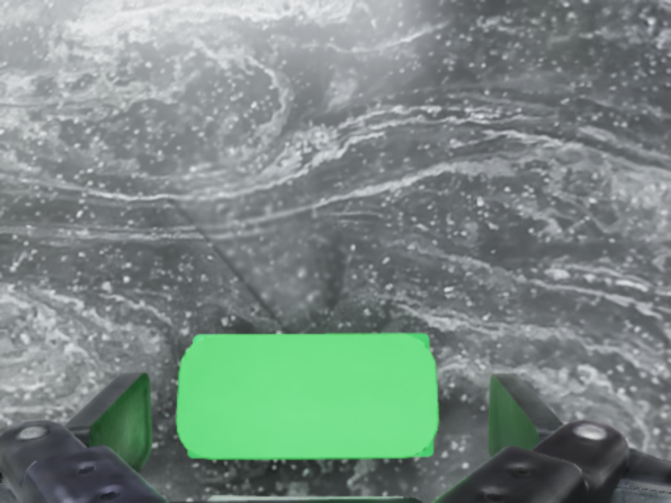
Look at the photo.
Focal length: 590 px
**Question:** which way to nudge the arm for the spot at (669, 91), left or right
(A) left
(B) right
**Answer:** B

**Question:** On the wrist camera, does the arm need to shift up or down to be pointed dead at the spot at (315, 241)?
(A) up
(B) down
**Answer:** A

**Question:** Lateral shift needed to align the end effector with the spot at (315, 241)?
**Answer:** Left by 2 millimetres.

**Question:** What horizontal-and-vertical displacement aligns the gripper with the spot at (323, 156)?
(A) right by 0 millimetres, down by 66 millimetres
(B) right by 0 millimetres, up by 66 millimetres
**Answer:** B

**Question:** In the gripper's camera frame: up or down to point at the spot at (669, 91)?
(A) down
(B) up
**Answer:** B

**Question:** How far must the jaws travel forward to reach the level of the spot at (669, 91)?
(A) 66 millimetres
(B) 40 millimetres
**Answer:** B

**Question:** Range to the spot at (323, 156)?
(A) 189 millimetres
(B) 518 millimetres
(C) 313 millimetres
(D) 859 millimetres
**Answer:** A

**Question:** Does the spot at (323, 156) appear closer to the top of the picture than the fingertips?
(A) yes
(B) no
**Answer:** A

